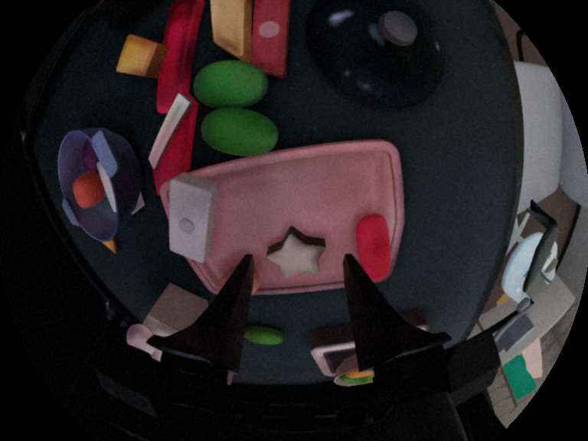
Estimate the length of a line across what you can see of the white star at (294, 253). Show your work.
True size ≈ 4.7 cm
Edge pixels: (271, 245), (319, 263)
Size in the image = √((319 - 271)² + (263 - 245)²) = 51 px
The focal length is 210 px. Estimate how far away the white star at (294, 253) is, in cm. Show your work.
Distance = focal length × true size / size in the image = 210 × 4.7 / 51 = 19.4 cm
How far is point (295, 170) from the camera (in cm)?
15.7
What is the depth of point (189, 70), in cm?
12.2
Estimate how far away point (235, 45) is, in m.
0.099
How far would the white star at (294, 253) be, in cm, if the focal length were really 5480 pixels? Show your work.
Distance = focal length × true size / size in the image = 5480 × 4.7 / 51 = 505.0 cm
